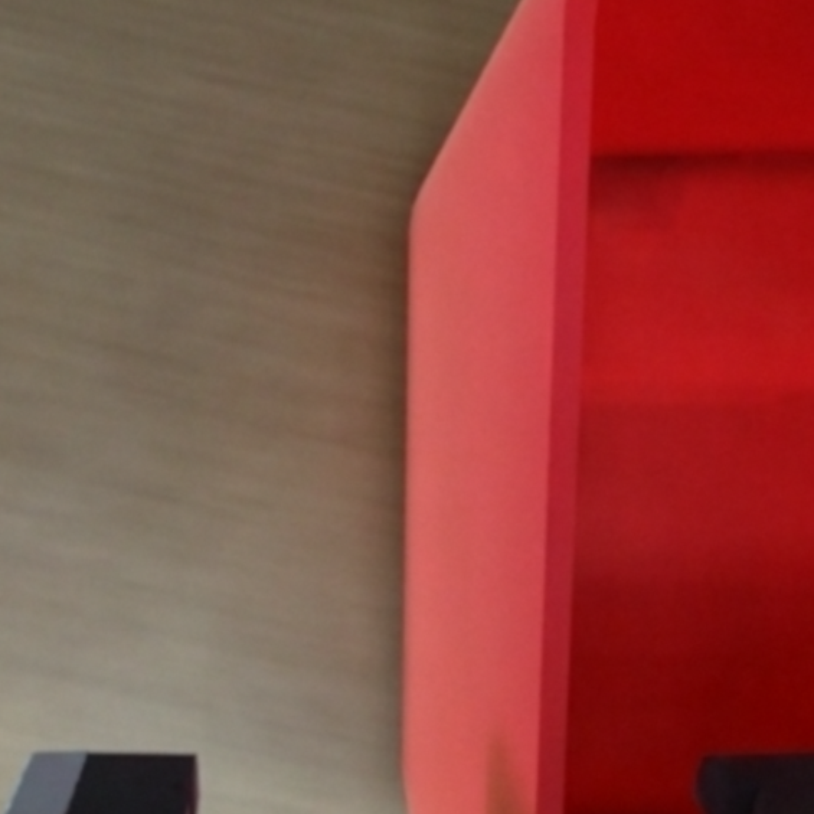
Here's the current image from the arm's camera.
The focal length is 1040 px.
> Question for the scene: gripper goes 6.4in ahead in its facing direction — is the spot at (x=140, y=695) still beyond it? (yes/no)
No.
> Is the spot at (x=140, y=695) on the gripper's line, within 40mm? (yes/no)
No.
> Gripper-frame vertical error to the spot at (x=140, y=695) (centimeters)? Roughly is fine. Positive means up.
-4
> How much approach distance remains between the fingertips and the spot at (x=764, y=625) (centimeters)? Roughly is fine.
9
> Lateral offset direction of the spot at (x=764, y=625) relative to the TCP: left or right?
right
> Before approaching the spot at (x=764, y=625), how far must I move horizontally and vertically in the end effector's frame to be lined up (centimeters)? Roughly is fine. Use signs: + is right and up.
[7, -2]
